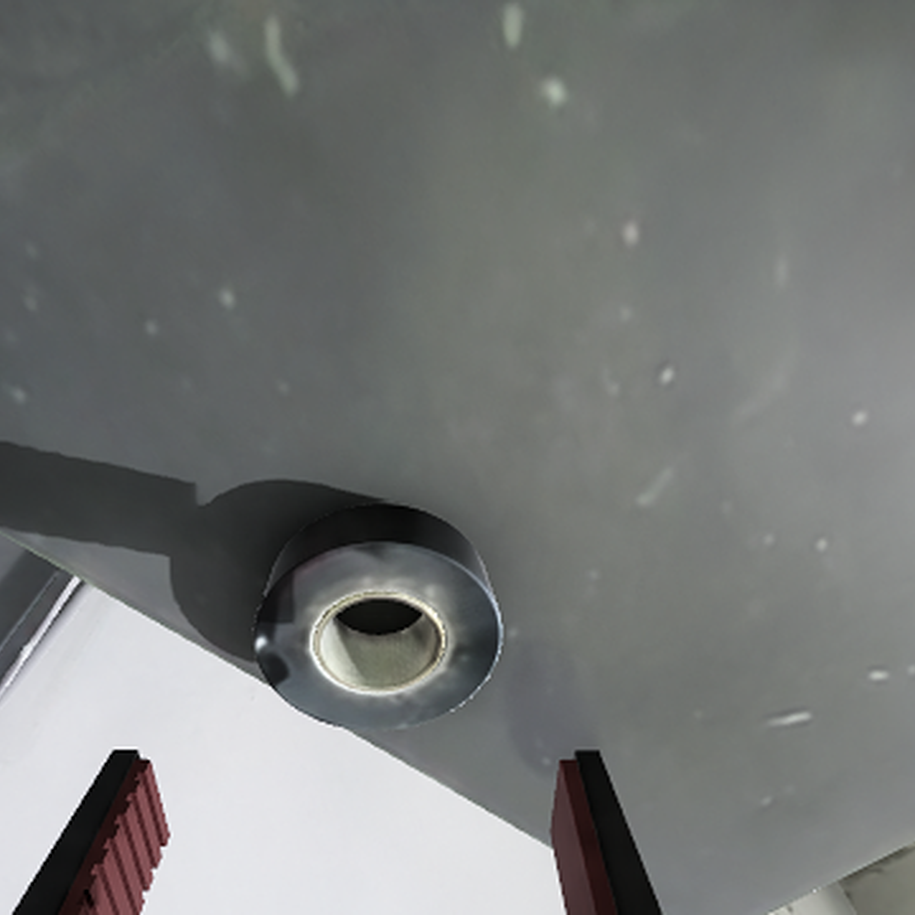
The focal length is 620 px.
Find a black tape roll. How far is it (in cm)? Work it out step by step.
Pixel: (397, 664)
Endpoints: (257, 617), (500, 617)
Apparent size = 500 - 257 = 243 px
Real size ≈ 6.1 cm
Depth = focal length × real size / apparent size = 620 × 6.1 / 243 = 15.6 cm
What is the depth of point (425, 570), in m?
0.150
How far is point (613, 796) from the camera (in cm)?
10.6
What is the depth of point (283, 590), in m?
0.150
